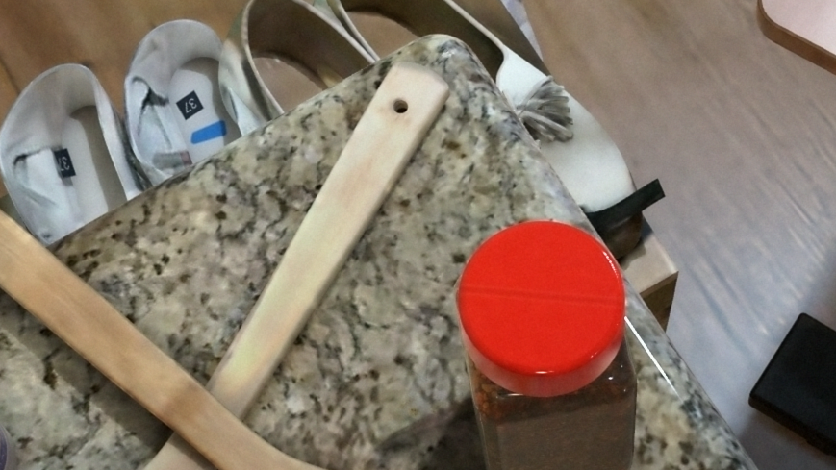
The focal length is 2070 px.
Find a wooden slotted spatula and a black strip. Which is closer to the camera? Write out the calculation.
Wooden slotted spatula: at (277, 330), depth: about 83.5 cm
Black strip: at (610, 214), depth: about 123.0 cm
Depths: 83.5 < 123.0
Closer: wooden slotted spatula
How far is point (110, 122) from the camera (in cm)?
128.4
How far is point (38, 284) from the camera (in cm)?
84.3
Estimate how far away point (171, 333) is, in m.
0.848
